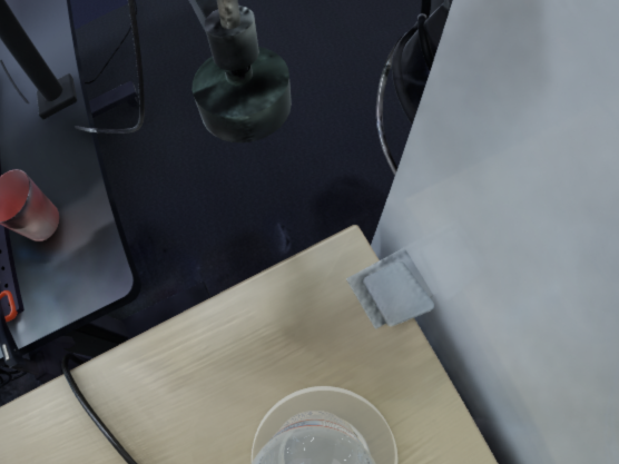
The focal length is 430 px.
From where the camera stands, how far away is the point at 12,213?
1.512ft

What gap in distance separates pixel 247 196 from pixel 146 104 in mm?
586

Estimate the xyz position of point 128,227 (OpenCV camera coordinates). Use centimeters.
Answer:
(-59.5, -1.8, 133.3)

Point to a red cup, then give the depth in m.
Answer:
(37, 211), 0.438 m

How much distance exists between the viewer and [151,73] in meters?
1.573

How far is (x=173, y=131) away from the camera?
1.465 metres

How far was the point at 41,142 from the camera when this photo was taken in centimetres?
54.0

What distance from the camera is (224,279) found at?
1.268 m

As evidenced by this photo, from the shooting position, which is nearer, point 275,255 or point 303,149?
point 275,255

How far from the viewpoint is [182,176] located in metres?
1.398

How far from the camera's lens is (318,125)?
146.5 cm

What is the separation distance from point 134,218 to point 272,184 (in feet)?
1.550

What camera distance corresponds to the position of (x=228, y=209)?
1.351 m

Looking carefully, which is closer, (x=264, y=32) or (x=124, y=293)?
(x=124, y=293)

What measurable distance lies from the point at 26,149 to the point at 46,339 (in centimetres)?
28.5

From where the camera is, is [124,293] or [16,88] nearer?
[124,293]

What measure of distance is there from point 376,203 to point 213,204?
522 millimetres

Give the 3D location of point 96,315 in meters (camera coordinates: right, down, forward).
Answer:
(-0.255, 0.097, 0.465)
